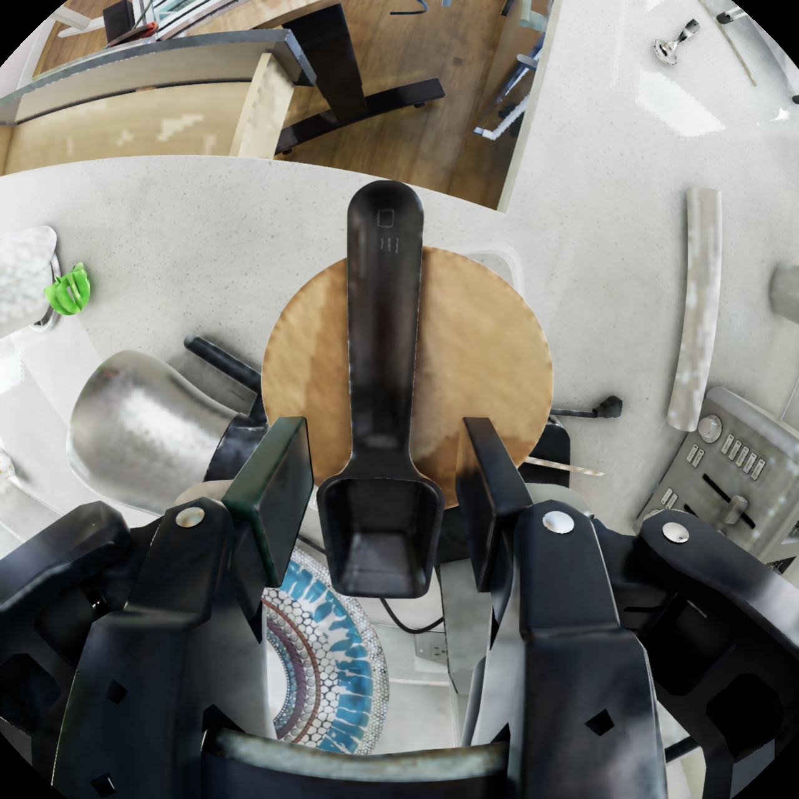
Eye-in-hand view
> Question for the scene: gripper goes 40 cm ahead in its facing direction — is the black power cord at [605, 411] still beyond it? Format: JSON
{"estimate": false}
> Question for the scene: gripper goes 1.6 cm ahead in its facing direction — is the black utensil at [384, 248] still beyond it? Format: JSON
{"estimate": true}
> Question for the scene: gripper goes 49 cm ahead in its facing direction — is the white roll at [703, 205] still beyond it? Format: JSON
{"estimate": false}
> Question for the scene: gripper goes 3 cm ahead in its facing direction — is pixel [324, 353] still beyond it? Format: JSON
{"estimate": true}
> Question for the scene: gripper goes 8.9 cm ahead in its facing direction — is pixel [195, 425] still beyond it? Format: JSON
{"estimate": true}
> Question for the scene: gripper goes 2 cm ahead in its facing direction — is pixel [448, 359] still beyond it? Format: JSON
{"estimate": true}
